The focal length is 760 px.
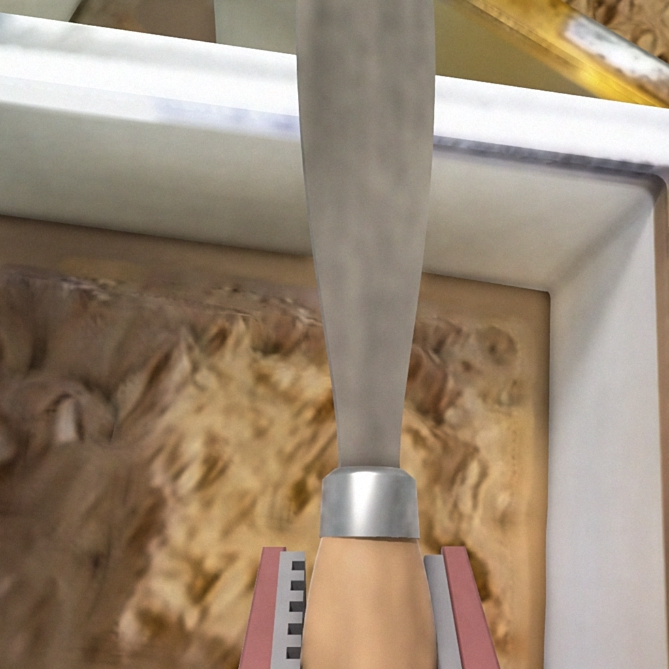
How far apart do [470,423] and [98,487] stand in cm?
12.3

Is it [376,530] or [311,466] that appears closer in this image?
[376,530]

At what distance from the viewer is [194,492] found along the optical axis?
248 millimetres

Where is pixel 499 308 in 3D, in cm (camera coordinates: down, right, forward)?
(-0.9, 5.8, 26.8)

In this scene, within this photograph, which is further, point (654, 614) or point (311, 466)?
point (311, 466)

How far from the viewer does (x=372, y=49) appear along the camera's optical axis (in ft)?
0.452

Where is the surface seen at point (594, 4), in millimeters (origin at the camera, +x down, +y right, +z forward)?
(-137, 108, 316)

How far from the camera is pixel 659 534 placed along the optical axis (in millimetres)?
179

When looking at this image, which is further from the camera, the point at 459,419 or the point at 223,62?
the point at 459,419

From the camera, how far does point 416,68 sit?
0.460 ft

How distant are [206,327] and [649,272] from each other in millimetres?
138

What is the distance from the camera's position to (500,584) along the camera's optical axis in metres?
0.239

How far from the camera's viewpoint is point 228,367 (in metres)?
0.254

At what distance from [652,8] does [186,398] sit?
0.249 meters

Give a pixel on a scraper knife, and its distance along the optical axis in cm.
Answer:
(350, 127), 13.1 cm

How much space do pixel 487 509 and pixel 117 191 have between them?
0.157 metres

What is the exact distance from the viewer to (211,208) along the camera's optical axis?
0.241 metres

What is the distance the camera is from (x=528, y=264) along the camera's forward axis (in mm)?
256
